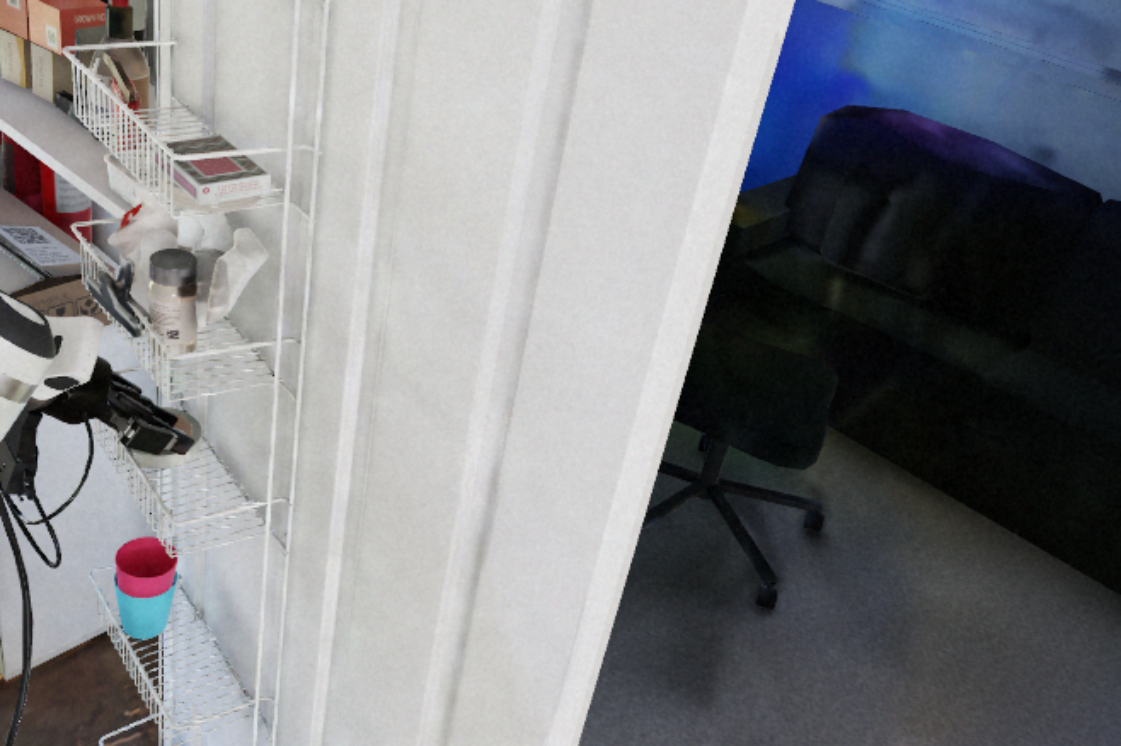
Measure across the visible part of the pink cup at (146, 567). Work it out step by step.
True span ≈ 7.4 cm
Endpoints: (116, 567), (177, 567)
Span in pixels = 177 − 116 = 61 px
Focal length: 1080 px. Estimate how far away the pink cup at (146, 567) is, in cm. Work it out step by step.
Depth = focal length × true span / span in pixels = 1080 × 7.4 / 61 = 131.0 cm
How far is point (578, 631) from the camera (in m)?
0.76
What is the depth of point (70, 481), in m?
2.09
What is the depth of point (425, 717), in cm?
99.0
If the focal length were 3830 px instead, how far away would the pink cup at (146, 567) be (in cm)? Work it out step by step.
Depth = focal length × true span / span in pixels = 3830 × 7.4 / 61 = 464.6 cm
